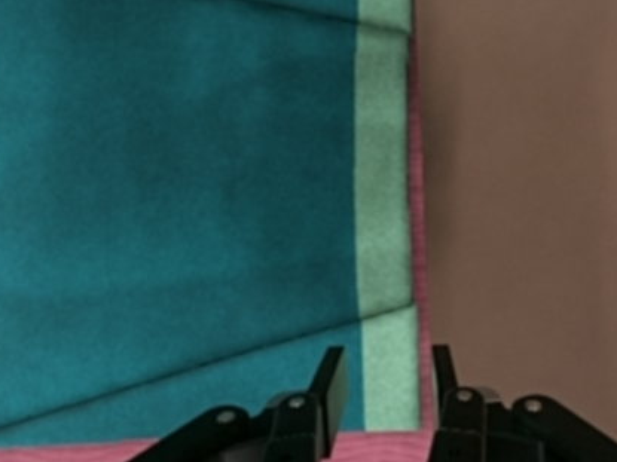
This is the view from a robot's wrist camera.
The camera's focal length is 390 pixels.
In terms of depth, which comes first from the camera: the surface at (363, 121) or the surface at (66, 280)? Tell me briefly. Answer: The surface at (363, 121) sits closer.
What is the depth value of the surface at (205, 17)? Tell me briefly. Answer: Approximately 0.222 meters.
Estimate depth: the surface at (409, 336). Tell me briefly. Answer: It's 0.185 meters away.
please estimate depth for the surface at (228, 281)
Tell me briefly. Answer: It's 0.217 meters away.
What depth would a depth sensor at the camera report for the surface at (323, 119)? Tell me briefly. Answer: About 0.203 meters.
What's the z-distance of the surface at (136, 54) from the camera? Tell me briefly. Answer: It's 0.233 meters away.
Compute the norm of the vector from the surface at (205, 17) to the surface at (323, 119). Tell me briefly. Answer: Around 0.083 meters.
